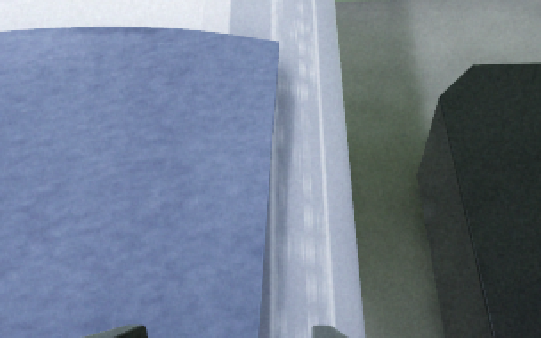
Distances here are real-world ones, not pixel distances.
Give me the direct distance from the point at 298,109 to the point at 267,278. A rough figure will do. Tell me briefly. Roughly 5 cm in a straight line.
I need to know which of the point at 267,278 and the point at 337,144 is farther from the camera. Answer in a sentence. The point at 337,144, it's more distant.
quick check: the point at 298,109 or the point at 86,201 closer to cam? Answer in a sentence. The point at 86,201 is in front.
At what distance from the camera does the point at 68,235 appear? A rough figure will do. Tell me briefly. Estimated at 13 cm.
